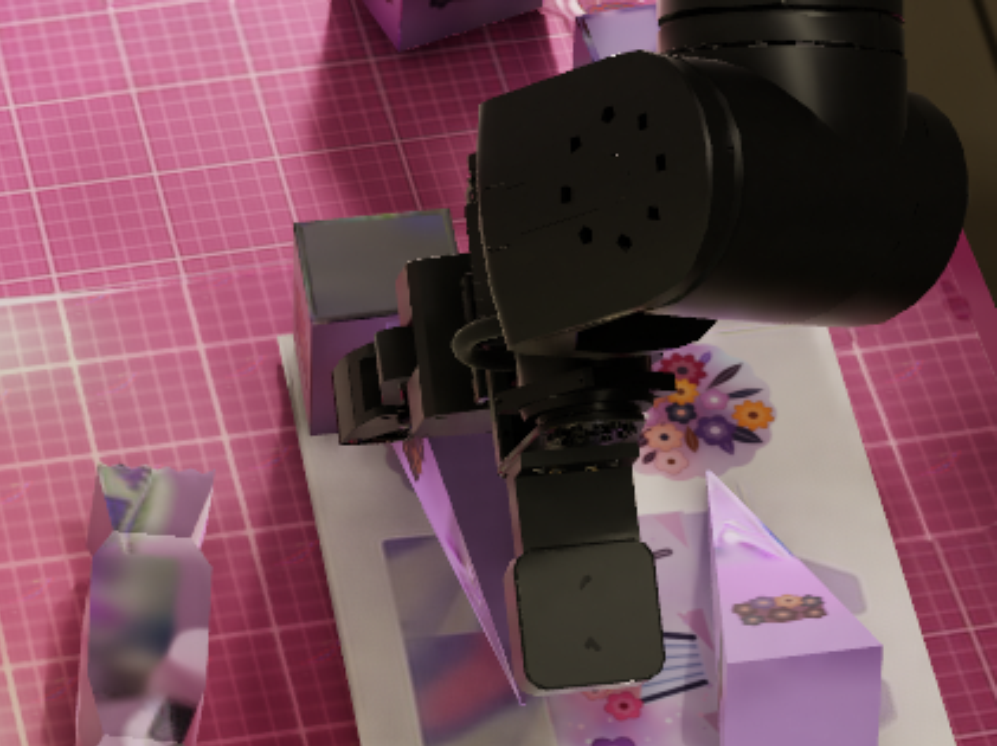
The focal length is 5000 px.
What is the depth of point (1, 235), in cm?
198.0
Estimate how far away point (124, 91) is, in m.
2.037
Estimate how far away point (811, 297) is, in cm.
149.7
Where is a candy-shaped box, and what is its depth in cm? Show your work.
Position in the image: (155, 714)
Edge pixels: (80, 661), (205, 666)
Apparent size = √((205 − 80)² + (666 − 661)²) = 125 px
Physical size ≈ 4.4 cm
Distance from the camera = focal length × physical size ÷ apparent size = 5000 × 4.4 ÷ 125 = 176.0 cm
